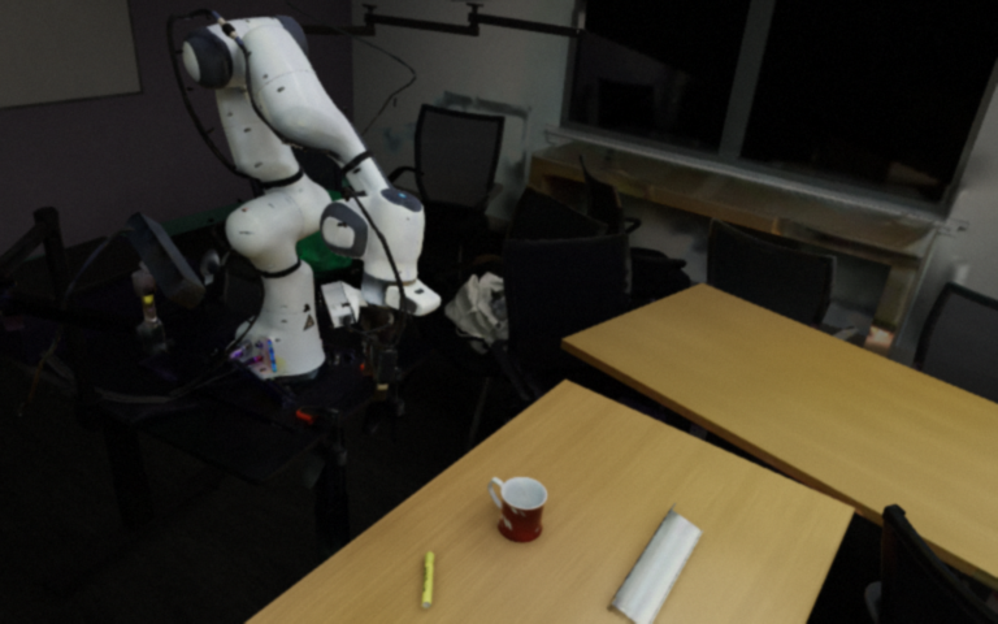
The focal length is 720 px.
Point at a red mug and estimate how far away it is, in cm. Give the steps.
Pixel: (516, 520)
Edge pixels: (517, 477), (517, 542)
Size in the image = 542 - 477 = 65 px
Actual size ~ 12.5 cm
Distance = focal length * actual size / size in the image = 720 * 12.5 / 65 = 138.5 cm
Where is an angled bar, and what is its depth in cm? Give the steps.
Pixel: (663, 558)
Edge pixels: (639, 555), (677, 579)
Size in the image = sqrt((677 - 639)**2 + (579 - 555)**2) = 45 px
Actual size ~ 8.8 cm
Distance = focal length * actual size / size in the image = 720 * 8.8 / 45 = 140.8 cm
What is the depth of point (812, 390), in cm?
202.7
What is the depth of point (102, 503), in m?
2.447
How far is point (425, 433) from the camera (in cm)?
291.6
